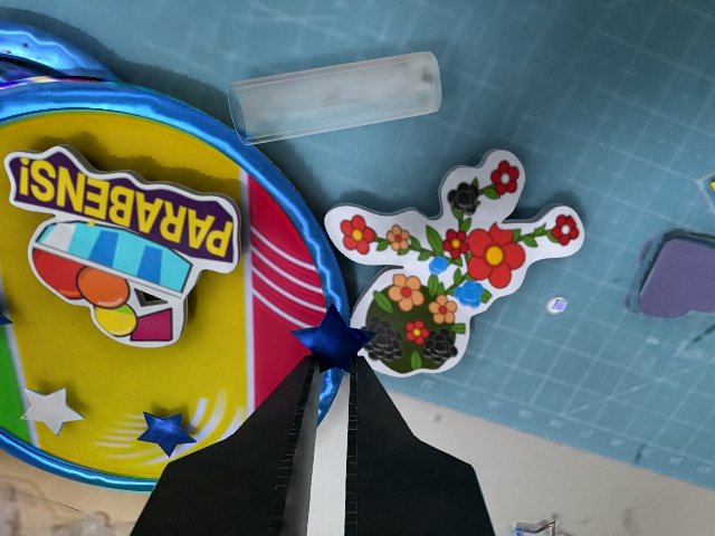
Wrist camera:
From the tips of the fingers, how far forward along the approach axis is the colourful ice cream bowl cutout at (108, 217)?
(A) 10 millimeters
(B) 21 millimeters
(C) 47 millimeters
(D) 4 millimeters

B

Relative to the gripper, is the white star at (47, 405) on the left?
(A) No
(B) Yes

B

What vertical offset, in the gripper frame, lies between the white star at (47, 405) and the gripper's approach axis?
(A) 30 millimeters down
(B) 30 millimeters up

A

